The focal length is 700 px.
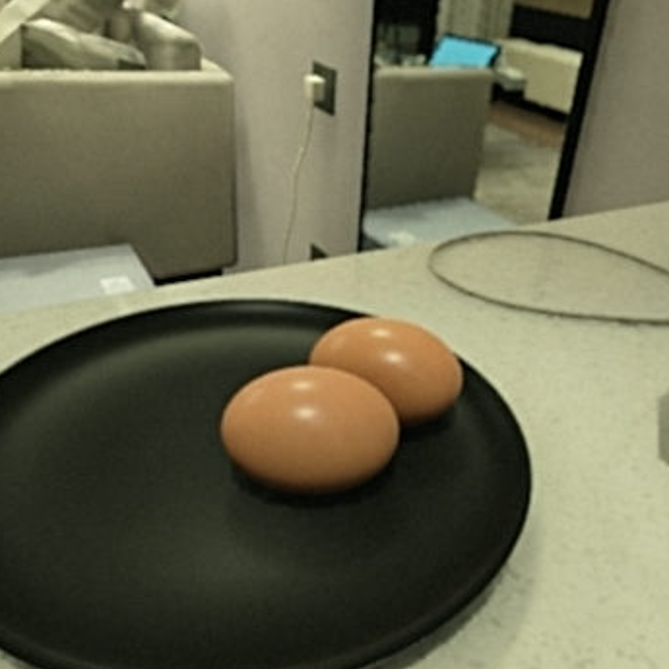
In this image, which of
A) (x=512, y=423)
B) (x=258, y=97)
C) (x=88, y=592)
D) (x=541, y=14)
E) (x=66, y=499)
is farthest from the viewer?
(x=258, y=97)

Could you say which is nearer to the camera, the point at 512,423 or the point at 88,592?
the point at 88,592

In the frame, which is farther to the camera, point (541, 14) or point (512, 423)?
point (541, 14)

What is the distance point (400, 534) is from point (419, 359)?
0.062 metres

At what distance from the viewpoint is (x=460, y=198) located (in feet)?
3.577

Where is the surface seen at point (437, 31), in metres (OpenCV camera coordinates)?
(0.158, -0.456, 1.060)

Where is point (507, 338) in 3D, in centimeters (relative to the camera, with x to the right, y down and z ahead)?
(9.1, 0.2, 35.8)

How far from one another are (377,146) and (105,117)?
2.430 ft

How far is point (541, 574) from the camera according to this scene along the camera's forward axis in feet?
0.734

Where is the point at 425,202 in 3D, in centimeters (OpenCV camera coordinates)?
(15.6, -22.1, 117.6)

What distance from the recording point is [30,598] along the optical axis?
20.0 cm

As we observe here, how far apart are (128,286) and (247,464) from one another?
1474mm

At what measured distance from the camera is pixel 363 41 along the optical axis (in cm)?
125.5

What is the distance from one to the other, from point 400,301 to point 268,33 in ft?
4.495

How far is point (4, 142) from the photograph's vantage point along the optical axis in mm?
1615

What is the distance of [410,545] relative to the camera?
0.222 metres

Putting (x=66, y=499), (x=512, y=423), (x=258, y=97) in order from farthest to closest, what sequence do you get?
(x=258, y=97) > (x=512, y=423) > (x=66, y=499)

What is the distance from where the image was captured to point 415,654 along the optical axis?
19.8 cm

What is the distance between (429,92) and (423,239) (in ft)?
0.785

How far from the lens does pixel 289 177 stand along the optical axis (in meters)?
1.643

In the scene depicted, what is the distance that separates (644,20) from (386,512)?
0.730 meters

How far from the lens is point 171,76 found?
172.0 cm

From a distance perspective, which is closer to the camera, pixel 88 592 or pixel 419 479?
pixel 88 592
